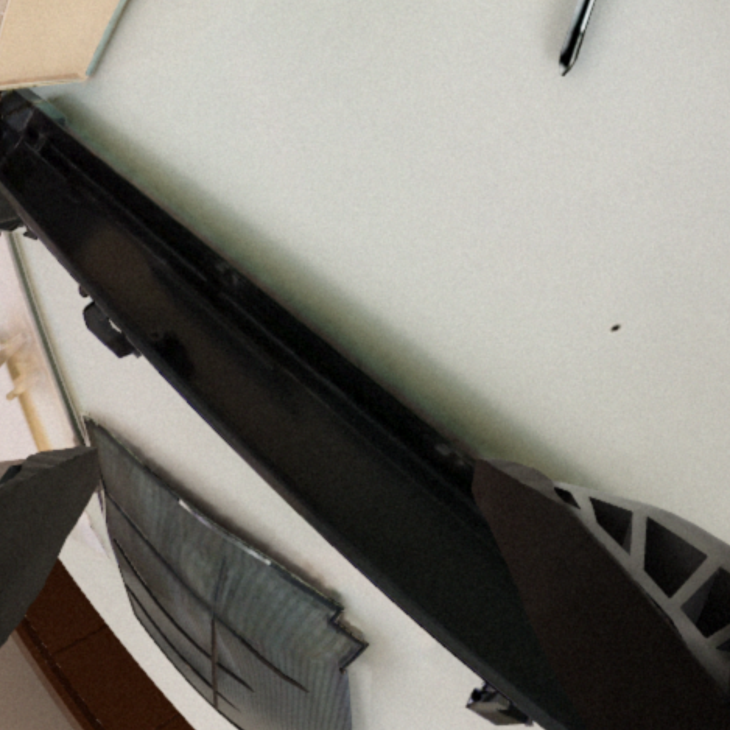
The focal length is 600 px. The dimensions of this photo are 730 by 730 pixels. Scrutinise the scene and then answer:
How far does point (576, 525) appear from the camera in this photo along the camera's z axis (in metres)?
0.09

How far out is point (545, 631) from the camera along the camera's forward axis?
0.09 metres

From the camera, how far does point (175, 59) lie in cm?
24.8

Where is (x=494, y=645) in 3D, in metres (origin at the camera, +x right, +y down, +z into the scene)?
(0.047, 0.098, 0.194)

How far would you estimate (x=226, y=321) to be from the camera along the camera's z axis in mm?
255

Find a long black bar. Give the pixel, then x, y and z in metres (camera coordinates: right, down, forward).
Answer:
(192, 335), at (-0.076, -0.012, 0.257)

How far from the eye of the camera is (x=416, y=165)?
0.634 ft

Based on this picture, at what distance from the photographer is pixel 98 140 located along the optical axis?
0.32m

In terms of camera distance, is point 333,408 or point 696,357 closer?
point 696,357

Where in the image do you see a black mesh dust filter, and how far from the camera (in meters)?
(214, 586), 0.369 meters

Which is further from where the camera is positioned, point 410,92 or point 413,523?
point 413,523

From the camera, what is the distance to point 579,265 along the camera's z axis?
171 mm

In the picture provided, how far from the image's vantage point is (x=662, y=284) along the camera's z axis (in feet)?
0.51

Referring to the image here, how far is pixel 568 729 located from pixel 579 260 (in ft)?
0.51

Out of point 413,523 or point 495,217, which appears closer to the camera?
point 495,217

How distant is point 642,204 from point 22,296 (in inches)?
19.37

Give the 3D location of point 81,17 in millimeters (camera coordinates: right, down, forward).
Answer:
(-143, -177, 248)

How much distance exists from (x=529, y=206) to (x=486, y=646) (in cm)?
14.7
